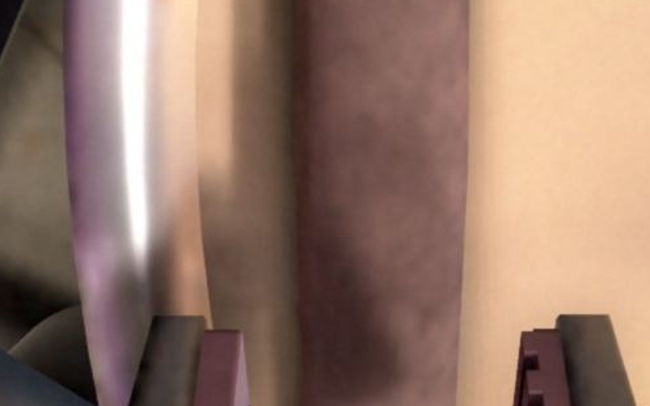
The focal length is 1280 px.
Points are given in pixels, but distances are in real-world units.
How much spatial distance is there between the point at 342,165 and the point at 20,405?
492mm

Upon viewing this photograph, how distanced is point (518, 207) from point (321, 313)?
2.5 cm

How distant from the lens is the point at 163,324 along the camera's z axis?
101mm

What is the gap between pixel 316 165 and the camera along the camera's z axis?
12.7cm

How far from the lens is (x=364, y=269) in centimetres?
12.8

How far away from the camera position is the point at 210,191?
0.454 feet

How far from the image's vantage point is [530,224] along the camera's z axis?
13.8 cm

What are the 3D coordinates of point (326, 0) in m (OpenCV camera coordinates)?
(0.000, -0.019, 0.122)

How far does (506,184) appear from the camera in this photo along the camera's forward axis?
13.7cm

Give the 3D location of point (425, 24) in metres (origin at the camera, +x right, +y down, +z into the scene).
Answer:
(0.010, -0.017, 0.121)

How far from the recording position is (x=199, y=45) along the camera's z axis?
0.134m

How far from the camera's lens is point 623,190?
137 millimetres

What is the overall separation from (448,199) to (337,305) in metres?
0.016

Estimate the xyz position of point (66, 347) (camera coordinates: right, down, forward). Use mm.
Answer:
(-136, 76, 674)

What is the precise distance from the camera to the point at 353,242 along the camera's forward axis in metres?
0.127
